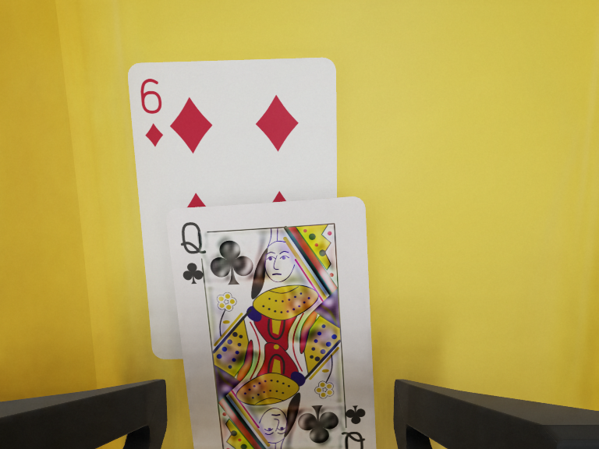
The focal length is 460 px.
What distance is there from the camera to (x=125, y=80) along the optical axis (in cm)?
12.3

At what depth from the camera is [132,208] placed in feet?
0.423

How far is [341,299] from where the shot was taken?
13.0 cm

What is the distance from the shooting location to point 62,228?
107 mm

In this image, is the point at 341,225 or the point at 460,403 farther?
the point at 341,225

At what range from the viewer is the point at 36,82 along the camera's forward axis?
0.097m

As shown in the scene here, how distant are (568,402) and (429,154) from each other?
86 millimetres

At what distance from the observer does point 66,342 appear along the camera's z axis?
10.9 centimetres

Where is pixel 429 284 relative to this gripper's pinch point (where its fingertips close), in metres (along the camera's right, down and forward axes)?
(0.043, -0.033, 0.002)

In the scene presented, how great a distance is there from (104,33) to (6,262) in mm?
64

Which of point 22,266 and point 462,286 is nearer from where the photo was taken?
point 22,266

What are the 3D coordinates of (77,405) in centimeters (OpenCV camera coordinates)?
(-3.9, 3.2, 8.1)

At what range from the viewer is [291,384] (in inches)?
5.32

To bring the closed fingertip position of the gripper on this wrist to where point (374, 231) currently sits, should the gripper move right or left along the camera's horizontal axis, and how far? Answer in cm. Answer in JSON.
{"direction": "right", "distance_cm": 2.6}

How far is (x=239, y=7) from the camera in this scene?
0.390 ft

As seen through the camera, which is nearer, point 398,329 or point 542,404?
point 542,404

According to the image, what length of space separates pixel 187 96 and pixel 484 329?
106 millimetres

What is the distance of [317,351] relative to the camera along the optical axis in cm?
13.3

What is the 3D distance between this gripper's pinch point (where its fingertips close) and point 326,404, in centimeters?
1.5

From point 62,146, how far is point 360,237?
0.253ft

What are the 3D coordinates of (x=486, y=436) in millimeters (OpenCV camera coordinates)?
(29, 33, 71)

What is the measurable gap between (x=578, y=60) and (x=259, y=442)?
13.8cm

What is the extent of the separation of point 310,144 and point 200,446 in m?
0.095

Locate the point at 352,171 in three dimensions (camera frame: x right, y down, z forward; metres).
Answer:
(0.014, -0.015, 0.127)
